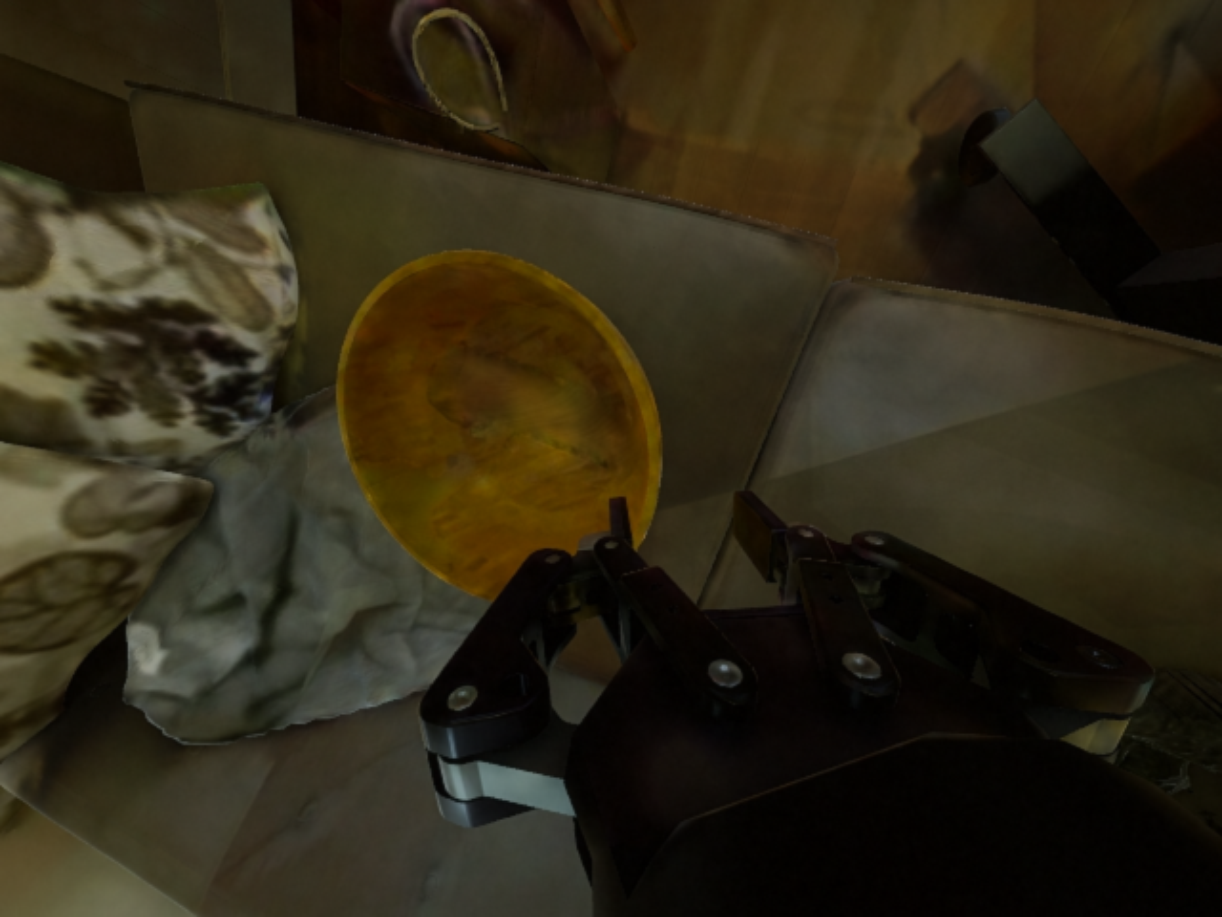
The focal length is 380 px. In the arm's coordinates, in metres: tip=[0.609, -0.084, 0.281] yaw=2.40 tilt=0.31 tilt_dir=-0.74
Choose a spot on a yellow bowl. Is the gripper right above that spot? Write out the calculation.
Yellow bowl: pixel (501, 348)
Where the gripper would land: (702, 413)
Gap right in the picture ≈ -0.194 m
Gap up in the picture ≈ 0.068 m
Picture right, in the arm's axes = (cos(yaw), sin(yaw)) = (cos(2.40), sin(2.40)) = (-0.737, 0.675)
Picture up, in the arm's axes = (-sin(yaw), cos(yaw)) = (-0.675, -0.737)
Move = gap right · picture right + gap up · picture up = -0.194 · (-0.737, 0.675) + 0.068 · (-0.675, -0.737) = (0.097, -0.181) m
New position = tip + move = (0.609, -0.084) + (0.097, -0.181) = (0.706, -0.265) m
Length of the move = √(0.097² + (-0.181)²) = 0.205 m
Lined up (within 0.02 m)? 0.205 ≥ 0.02, so no
